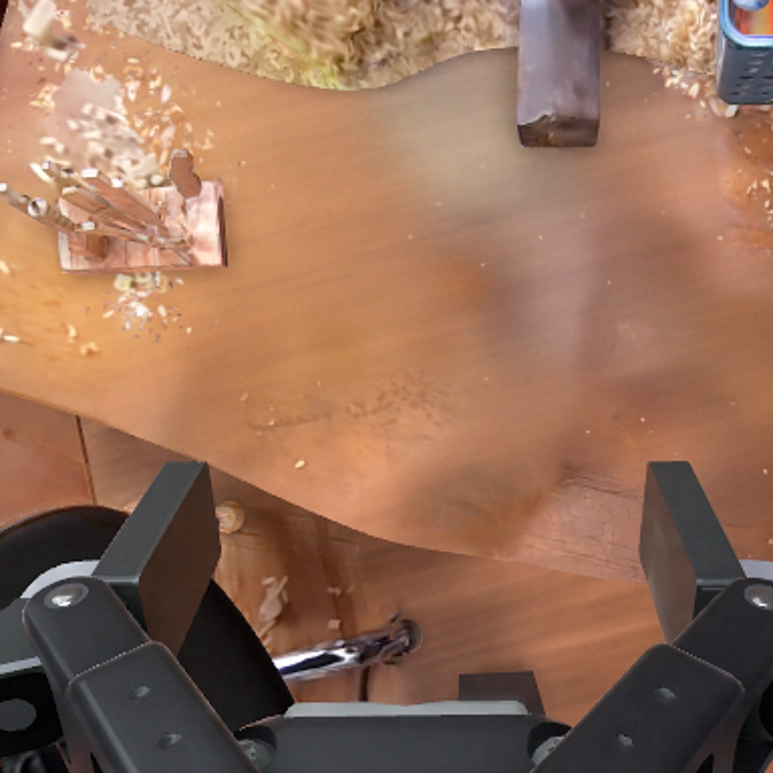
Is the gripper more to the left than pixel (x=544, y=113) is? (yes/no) yes
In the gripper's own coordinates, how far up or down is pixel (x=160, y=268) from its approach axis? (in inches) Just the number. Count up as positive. -2.4
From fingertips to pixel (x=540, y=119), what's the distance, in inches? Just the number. 16.2
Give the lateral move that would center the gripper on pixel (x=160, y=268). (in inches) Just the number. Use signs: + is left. +7.9
